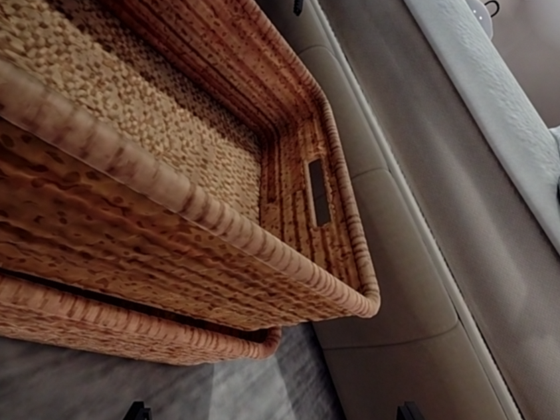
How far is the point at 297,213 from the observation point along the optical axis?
0.319m

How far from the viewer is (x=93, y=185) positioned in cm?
10.3

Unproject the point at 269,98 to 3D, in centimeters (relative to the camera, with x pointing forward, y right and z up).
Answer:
(38.7, -1.4, 14.4)

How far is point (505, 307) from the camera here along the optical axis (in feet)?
1.304

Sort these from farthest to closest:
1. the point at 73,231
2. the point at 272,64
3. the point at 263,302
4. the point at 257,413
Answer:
the point at 257,413, the point at 272,64, the point at 263,302, the point at 73,231

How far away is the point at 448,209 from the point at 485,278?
0.349ft

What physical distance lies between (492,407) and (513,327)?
0.107 m

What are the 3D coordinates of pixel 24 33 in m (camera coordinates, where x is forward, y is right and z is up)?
(0.214, -0.186, 0.128)

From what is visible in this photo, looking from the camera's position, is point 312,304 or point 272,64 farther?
point 272,64

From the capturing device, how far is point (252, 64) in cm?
35.2

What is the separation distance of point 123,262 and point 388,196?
35.2 centimetres

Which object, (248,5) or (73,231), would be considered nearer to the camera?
(73,231)

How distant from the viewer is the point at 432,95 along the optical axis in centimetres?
48.2

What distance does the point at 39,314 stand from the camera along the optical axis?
176mm

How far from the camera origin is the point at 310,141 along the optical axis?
0.368 m

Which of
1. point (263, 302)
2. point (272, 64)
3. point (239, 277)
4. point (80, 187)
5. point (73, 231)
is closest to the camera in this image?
point (80, 187)

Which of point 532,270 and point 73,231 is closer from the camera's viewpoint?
point 73,231

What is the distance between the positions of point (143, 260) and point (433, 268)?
38.0 cm

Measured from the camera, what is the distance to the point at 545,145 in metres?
0.444

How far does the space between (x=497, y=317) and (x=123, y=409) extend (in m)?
0.459

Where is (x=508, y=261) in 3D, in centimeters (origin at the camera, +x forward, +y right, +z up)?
(40.7, 31.1, -7.1)

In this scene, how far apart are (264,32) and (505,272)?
43.3 centimetres

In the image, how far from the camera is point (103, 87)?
0.822ft
